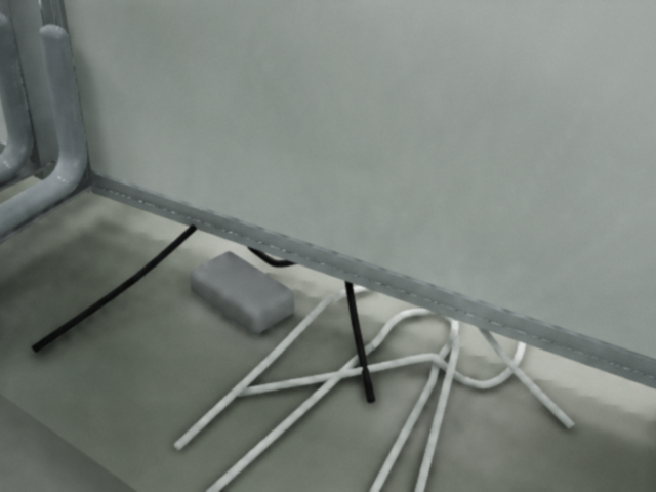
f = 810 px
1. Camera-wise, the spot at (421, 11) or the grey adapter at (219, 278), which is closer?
The spot at (421, 11)
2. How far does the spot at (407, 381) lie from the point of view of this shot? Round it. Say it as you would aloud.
Seventy-eight centimetres
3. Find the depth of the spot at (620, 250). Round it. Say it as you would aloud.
Sixty-six centimetres
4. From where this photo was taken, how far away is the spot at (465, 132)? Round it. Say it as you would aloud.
Sixty-eight centimetres
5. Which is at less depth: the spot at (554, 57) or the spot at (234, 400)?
The spot at (554, 57)
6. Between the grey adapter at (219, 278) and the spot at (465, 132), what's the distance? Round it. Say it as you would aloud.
Thirty-two centimetres
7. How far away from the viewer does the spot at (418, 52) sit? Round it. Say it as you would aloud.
Sixty-seven centimetres
